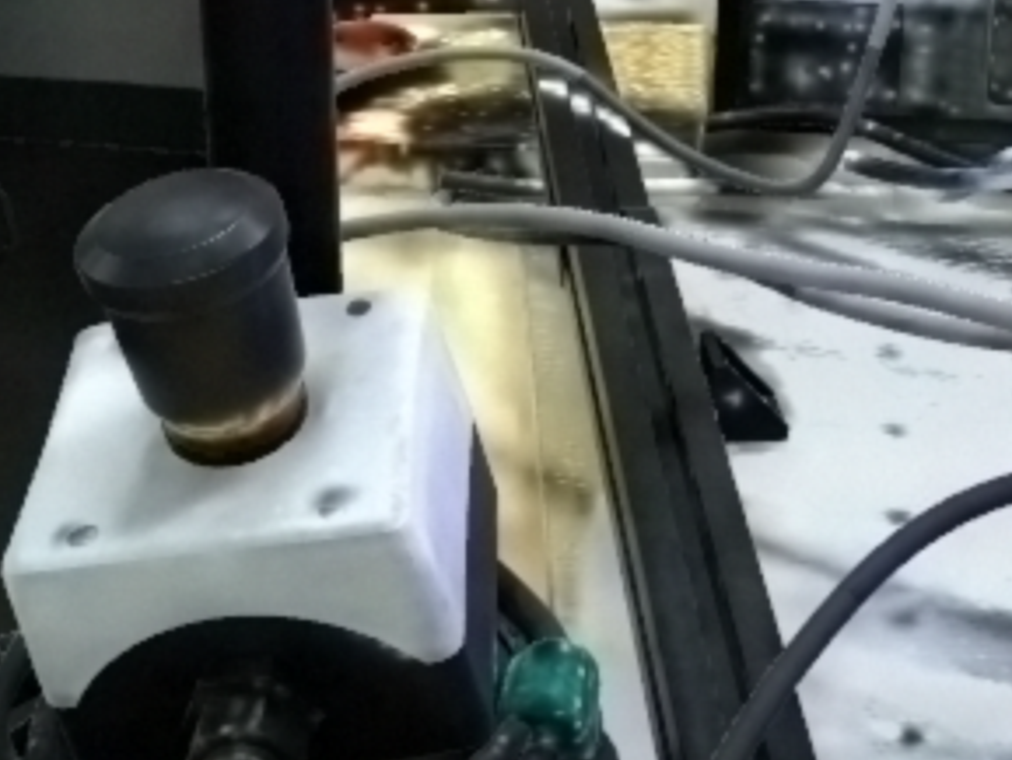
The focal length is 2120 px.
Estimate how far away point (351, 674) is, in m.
0.38
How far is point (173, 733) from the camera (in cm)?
39.2
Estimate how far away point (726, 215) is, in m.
0.66
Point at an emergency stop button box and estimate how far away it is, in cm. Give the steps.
Location: (183, 481)
Endpoints: (4, 560), (472, 414)
Apparent size = sqrt((472 - 4)**2 + (560 - 414)**2) = 490 px
Actual size ~ 9.7 cm
Depth = focal length * actual size / apparent size = 2120 * 9.7 / 490 = 42.0 cm
